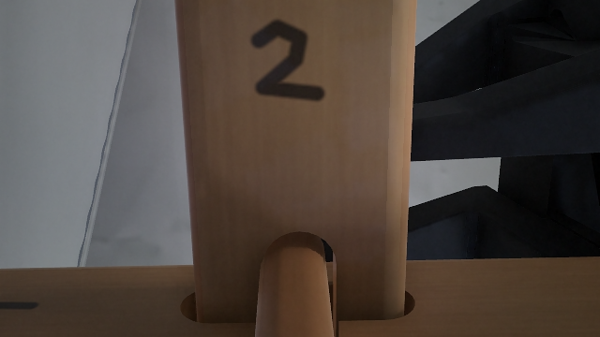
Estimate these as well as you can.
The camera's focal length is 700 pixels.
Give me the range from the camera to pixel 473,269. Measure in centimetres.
Around 10.1 cm
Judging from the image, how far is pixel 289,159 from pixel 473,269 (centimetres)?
Around 3.5 cm
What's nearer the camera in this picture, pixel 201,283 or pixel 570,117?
Pixel 201,283
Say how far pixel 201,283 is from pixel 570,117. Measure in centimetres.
Around 6.6 cm
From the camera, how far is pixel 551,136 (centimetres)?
Around 11.5 cm
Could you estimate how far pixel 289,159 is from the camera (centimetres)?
Around 8.3 cm
